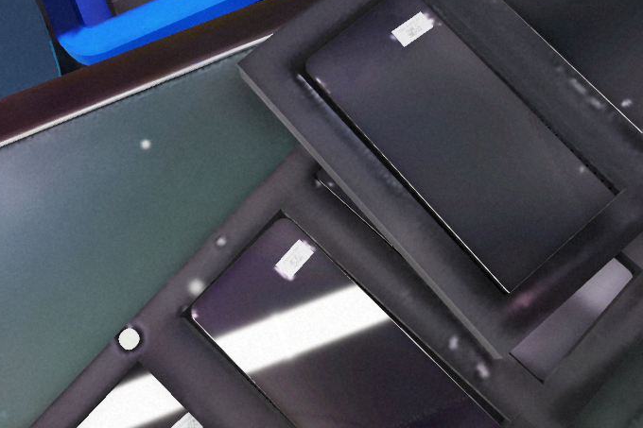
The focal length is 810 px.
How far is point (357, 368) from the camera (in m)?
0.438
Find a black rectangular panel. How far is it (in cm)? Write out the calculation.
Position in the image: (393, 60)
Opposite edges: (403, 180), (507, 86)
Size in pixels = sqrt((507 - 403)^2 + (180 - 86)^2) = 140 px
Physical size ≈ 7.8 cm
Depth = focal length * physical size / size in pixels = 810 * 7.8 / 140 = 45.1 cm
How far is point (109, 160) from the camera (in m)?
0.490
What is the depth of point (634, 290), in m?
0.428
